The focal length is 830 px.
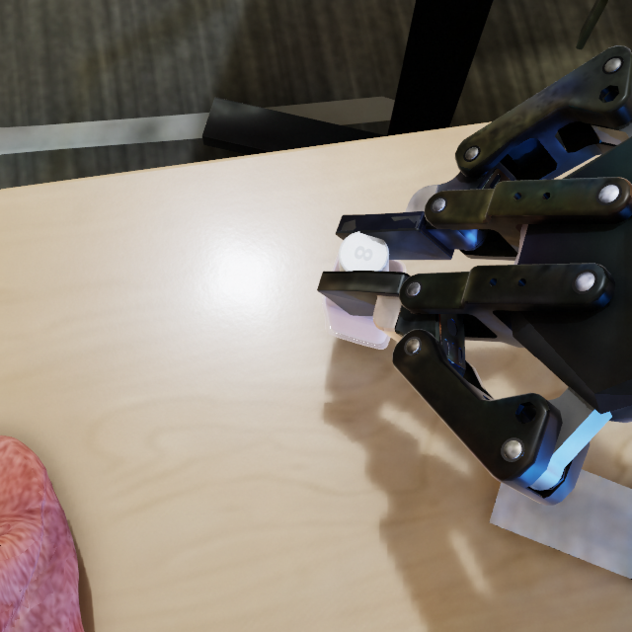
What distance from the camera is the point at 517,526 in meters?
0.344

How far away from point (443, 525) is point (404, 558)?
0.070ft

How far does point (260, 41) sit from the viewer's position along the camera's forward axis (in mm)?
1265

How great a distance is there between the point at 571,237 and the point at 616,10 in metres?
1.247

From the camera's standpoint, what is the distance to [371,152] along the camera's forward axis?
39.2cm

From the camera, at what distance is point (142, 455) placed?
1.139 ft

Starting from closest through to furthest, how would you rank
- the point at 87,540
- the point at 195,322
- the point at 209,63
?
the point at 87,540 < the point at 195,322 < the point at 209,63

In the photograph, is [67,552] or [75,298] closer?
[67,552]

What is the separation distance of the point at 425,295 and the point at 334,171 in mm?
155

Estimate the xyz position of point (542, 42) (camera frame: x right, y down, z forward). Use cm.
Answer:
(35.2, -42.4, 128.9)

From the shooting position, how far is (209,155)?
1207mm

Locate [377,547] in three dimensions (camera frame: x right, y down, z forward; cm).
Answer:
(2.5, 9.5, 34.1)

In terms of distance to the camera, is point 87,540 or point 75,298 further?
point 75,298

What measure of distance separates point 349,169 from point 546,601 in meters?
0.208

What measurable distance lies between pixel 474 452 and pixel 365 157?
0.681ft

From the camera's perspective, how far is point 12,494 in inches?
12.34

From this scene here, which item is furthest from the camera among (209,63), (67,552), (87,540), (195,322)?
(209,63)

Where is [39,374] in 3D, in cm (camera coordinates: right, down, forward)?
(-11.9, 2.5, 35.5)

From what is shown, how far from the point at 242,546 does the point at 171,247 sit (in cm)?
13.5

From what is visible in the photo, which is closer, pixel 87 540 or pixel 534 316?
pixel 534 316

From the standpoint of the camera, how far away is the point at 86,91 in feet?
4.025

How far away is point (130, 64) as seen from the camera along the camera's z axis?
1.243m

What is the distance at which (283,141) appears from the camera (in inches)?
44.13
